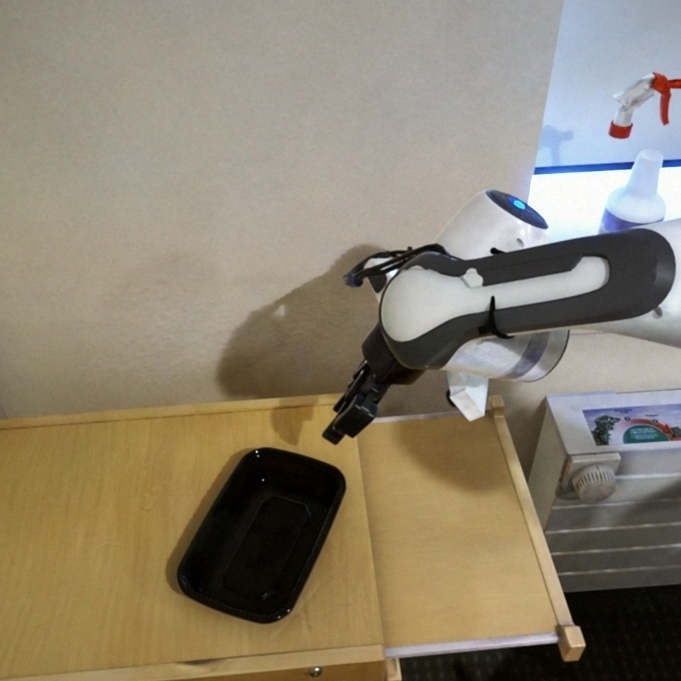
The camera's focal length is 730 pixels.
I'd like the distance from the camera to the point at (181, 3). about 780 mm
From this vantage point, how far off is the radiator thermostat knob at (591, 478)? about 1128 mm
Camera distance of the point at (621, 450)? about 1147 mm
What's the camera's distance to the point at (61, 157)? about 885 mm
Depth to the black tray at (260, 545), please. about 890 mm
